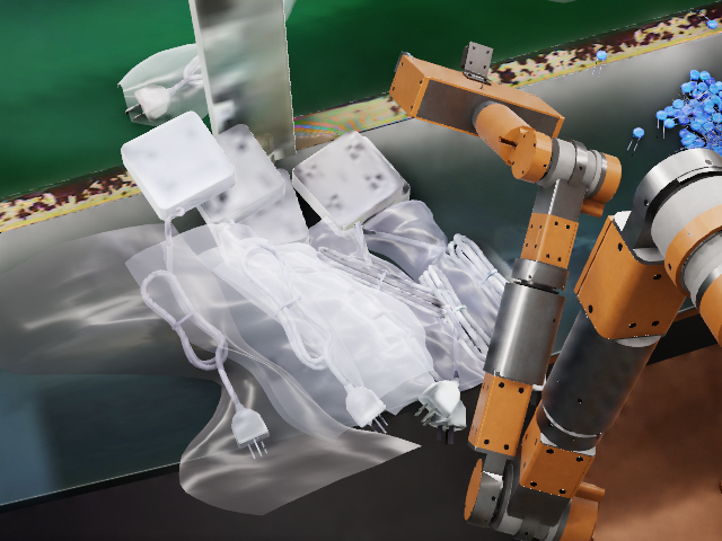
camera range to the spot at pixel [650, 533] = 1.87 meters.
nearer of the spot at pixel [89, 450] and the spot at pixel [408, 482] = The spot at pixel [89, 450].
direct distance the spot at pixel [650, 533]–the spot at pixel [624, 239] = 0.94 meters.
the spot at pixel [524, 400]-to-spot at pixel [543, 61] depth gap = 0.42 meters.
